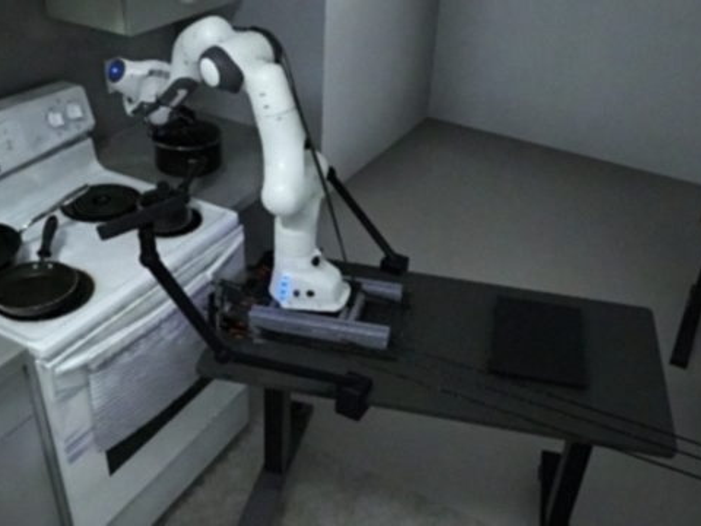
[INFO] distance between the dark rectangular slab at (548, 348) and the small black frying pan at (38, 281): 1.33 metres
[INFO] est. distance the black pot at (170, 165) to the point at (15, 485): 1.04 metres
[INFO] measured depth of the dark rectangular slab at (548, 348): 2.03 metres
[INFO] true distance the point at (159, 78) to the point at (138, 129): 0.69 metres
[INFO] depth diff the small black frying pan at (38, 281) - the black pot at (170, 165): -0.49 metres
